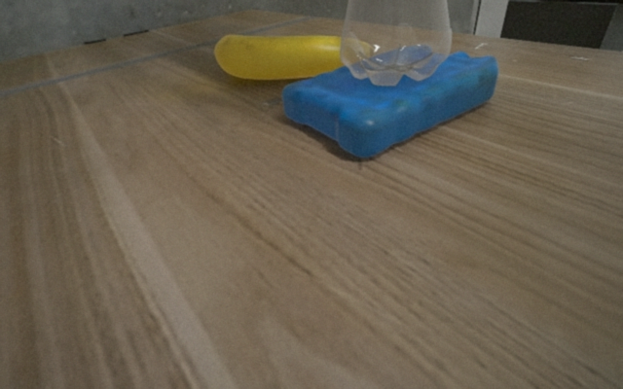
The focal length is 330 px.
farthest of the surface at (40,157) and the blue ice pack located at (364,107) - The surface at (40,157)
the surface at (375,193)/the surface at (277,17) closer to camera - The surface at (375,193)
farther from lens, the surface at (147,13) or the surface at (469,321) - The surface at (147,13)
viewer distance to the surface at (448,76) - 208 mm
est. distance the blue ice pack located at (364,107) to the surface at (469,321) - 121 mm
the surface at (284,258) range from camera - 132 mm
